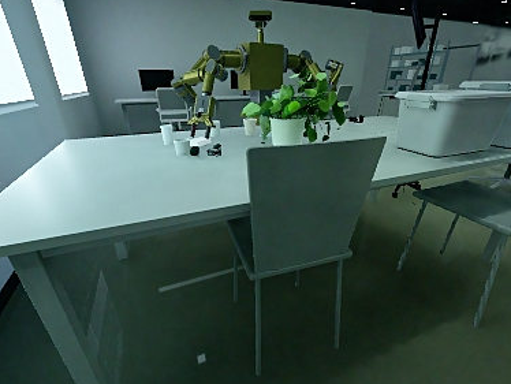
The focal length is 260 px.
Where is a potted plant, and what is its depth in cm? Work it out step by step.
Position in the image: (287, 122)
Edges: (262, 138), (335, 91)
Size in the image = sqrt((335 - 262)^2 + (138 - 91)^2) = 87 px
True size: about 38.6 cm
Depth = focal length * true size / size in the image = 260 * 38.6 / 87 = 115.4 cm
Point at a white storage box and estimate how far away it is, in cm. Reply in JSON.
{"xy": [435, 138], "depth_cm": 100.1}
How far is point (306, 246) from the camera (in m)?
0.822
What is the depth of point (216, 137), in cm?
144.0
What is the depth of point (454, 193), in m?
1.314
